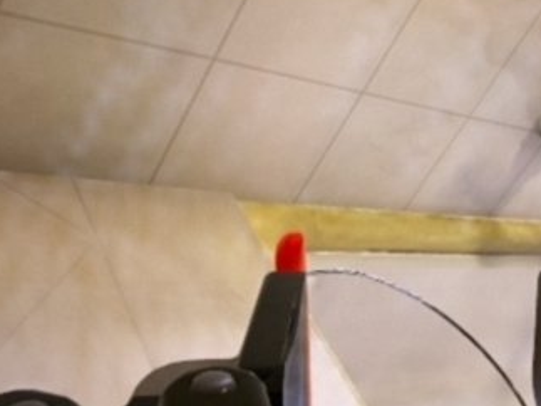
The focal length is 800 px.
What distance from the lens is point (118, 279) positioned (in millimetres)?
393

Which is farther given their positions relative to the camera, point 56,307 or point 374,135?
point 374,135

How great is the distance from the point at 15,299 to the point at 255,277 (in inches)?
5.29

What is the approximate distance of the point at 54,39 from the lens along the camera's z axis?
37.3 cm

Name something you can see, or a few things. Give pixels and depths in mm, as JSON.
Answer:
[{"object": "orange spoon", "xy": [297, 260], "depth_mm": 191}]

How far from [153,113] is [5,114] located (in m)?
0.07

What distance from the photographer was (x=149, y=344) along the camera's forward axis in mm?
370

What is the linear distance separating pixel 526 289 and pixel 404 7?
1.200 ft

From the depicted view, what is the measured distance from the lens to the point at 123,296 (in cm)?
38.6

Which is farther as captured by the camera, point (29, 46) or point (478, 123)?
point (478, 123)

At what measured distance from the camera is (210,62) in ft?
1.39

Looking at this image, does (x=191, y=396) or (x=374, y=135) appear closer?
(x=191, y=396)

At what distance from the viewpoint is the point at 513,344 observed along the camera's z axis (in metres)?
0.74

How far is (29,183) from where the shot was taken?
1.364 ft

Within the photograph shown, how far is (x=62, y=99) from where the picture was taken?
399 mm

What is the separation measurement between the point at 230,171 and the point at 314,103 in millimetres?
65

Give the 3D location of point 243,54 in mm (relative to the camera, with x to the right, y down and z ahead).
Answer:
(-14, -80, 428)

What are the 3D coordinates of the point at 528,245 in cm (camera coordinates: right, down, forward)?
(22.9, 3.9, 69.5)
